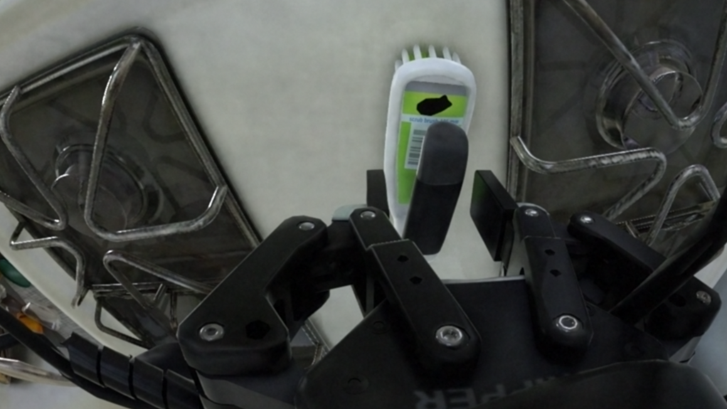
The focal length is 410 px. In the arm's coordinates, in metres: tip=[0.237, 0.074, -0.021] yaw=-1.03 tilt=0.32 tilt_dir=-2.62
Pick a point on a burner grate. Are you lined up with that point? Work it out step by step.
Burner grate: pixel (121, 71)
Spot straight below the gripper: (425, 184)
Error right in the picture ≈ -0.140 m
Error up in the picture ≈ 0.045 m
Picture right, in the arm's axes = (cos(yaw), sin(yaw)) = (cos(-1.03), sin(-1.03)) = (0.515, -0.857)
Picture up, in the arm's axes = (-sin(yaw), cos(yaw)) = (0.857, 0.515)
Move = error right × picture right + error up × picture up = -0.140 × (0.515, -0.857) + 0.045 × (0.857, 0.515) = (-0.034, 0.143) m
Goal = tip + move = (0.237, 0.074) + (-0.034, 0.143) = (0.203, 0.217) m
Distance to move = √((-0.034)² + 0.143²) = 0.147 m
Lined up (within 0.02 m)? 0.147 ≥ 0.02, so no
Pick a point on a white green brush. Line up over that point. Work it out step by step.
White green brush: pixel (420, 123)
Spot straight below the gripper: (425, 184)
Error right in the picture ≈ -0.001 m
Error up in the picture ≈ 0.014 m
Picture right, in the arm's axes = (cos(yaw), sin(yaw)) = (cos(-1.03), sin(-1.03)) = (0.515, -0.857)
Picture up, in the arm's axes = (-sin(yaw), cos(yaw)) = (0.857, 0.515)
Move = error right × picture right + error up × picture up = -0.001 × (0.515, -0.857) + 0.014 × (0.857, 0.515) = (0.011, 0.008) m
Goal = tip + move = (0.237, 0.074) + (0.011, 0.008) = (0.248, 0.082) m
Distance to move = √(0.011² + 0.008²) = 0.014 m
Lined up before the move (within 0.02 m)? 0.014 < 0.02, so yes
